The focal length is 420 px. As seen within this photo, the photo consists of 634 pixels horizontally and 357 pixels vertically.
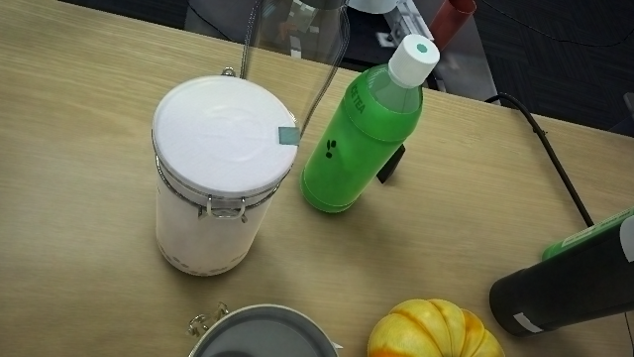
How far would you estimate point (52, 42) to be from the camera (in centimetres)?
45.8

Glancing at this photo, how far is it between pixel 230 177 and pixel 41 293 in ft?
0.693

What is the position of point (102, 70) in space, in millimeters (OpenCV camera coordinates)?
(-233, -117, 459)

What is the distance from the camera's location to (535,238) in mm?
533

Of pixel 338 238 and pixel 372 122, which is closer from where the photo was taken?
pixel 372 122

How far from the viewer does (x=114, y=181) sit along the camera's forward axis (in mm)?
402

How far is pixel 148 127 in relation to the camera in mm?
442

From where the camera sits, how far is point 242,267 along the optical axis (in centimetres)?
39.9

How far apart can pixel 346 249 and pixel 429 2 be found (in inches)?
26.44

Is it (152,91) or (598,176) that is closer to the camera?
(152,91)

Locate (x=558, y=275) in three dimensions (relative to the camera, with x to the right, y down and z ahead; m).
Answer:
(0.218, 0.087, 0.381)

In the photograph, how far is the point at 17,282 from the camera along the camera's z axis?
337mm

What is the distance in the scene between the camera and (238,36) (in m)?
0.679

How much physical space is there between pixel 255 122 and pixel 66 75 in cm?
28.5

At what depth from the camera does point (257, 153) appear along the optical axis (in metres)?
0.266

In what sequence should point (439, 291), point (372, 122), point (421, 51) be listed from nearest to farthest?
point (421, 51), point (372, 122), point (439, 291)

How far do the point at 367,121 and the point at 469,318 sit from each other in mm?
198
